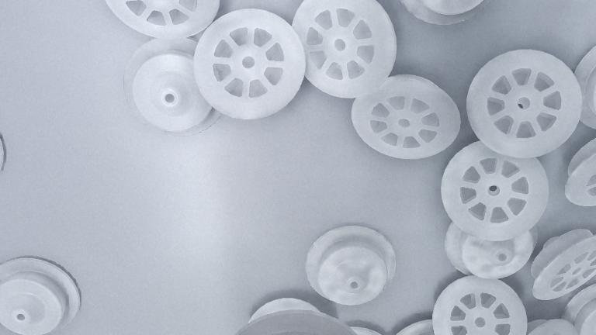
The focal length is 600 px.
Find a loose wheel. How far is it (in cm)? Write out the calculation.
Location: (355, 275)
Endpoints: (332, 300), (368, 228)
Size in pixels = sqrt((368 - 332)^2 + (300 - 228)^2) = 80 px
Real size ≈ 2.5 cm
Depth = focal length * real size / size in pixels = 600 * 2.5 / 80 = 18.8 cm
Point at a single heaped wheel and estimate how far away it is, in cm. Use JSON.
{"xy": [574, 246], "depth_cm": 16.7}
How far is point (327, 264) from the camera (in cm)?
17.8
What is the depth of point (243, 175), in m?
0.17
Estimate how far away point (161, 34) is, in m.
0.15
